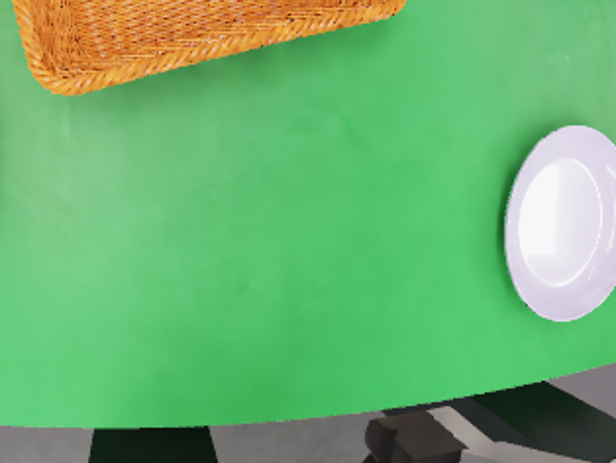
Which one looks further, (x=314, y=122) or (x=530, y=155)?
(x=530, y=155)

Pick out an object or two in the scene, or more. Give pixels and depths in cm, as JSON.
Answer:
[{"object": "light purple plate", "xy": [579, 259], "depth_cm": 60.0}]

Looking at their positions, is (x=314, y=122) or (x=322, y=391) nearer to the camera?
(x=314, y=122)

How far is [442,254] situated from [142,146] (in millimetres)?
303

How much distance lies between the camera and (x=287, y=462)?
1.332m

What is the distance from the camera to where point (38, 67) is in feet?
1.119

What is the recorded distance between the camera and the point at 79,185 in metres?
0.440

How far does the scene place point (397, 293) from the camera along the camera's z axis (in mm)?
539

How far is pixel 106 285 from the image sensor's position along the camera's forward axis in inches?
17.96

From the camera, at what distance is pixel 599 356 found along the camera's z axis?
2.092 ft

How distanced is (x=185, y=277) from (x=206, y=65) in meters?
0.184

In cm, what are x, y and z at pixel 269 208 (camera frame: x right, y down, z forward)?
(-3.4, -2.0, 49.2)

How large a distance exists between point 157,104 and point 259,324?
0.699 feet

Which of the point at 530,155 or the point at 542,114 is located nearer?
the point at 530,155

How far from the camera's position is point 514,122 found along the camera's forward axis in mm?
562

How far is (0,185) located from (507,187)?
0.485 m

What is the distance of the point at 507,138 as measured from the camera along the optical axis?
0.560 m

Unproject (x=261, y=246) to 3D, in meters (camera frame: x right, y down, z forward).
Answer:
(-0.040, 0.013, 0.494)
